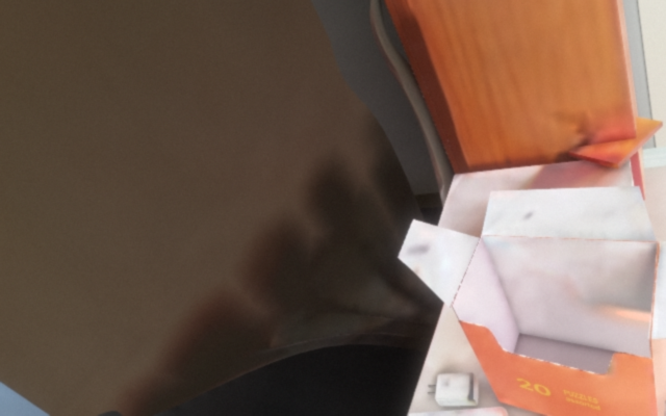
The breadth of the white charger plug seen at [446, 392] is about 6.2 centimetres.
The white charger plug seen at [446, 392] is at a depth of 68.1 centimetres.
